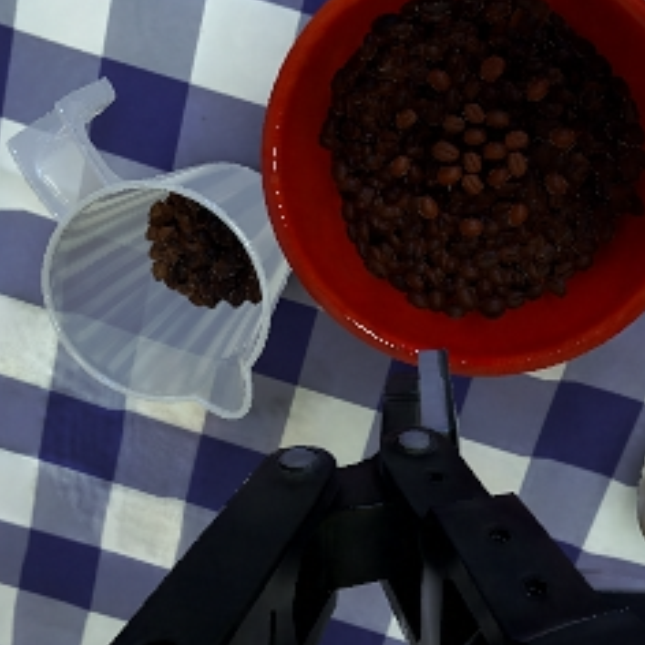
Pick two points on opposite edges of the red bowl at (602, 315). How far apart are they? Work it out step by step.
True size ≈ 16.3 cm
Edges: (329, 0), (642, 312)
Size in the image = sqrt((642 - 329)^2 + (312 - 0)^2) = 442 px
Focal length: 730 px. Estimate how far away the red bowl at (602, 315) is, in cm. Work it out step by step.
Distance from the camera = focal length * true size / size in the image = 730 * 16.3 / 442 = 26.9 cm
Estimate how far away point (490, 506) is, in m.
0.094
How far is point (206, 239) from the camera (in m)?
0.324
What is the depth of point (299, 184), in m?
0.289
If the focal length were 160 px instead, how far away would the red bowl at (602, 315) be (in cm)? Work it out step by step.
Distance from the camera = focal length * true size / size in the image = 160 * 16.3 / 442 = 5.9 cm
